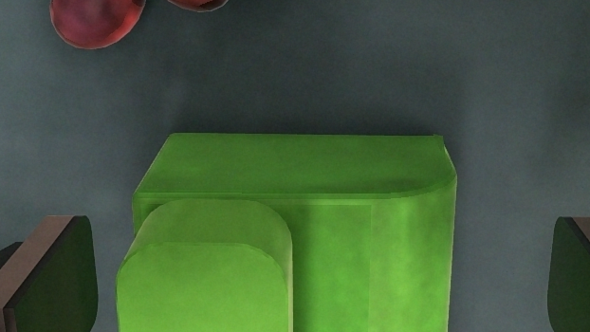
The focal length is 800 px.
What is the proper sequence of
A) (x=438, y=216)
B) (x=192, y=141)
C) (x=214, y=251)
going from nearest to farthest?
(x=214, y=251)
(x=438, y=216)
(x=192, y=141)

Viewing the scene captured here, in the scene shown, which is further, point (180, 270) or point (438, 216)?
point (438, 216)

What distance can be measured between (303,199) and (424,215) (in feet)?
0.077

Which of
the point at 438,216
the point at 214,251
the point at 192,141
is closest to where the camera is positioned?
the point at 214,251

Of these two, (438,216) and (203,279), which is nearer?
(203,279)

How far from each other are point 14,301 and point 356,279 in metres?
0.063

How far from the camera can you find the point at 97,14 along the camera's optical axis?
0.515 ft

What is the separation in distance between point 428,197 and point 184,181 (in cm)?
4.6

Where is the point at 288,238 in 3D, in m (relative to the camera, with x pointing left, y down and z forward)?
(0.001, 0.013, 0.145)

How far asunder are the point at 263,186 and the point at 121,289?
3.3cm

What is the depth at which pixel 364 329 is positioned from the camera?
0.155 meters

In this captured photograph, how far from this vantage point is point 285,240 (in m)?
0.143

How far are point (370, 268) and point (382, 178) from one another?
17 mm

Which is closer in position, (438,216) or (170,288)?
(170,288)

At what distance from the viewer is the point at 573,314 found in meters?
0.134

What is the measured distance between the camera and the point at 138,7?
0.530 ft

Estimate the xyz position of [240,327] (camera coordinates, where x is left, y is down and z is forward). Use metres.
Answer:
(0.009, 0.027, 0.135)

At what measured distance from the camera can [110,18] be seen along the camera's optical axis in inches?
6.23

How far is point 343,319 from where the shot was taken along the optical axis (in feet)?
0.507

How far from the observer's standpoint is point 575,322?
0.437 ft

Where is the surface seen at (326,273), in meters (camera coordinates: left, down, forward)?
(-0.006, 0.020, 0.151)

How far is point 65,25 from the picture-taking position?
0.522 feet
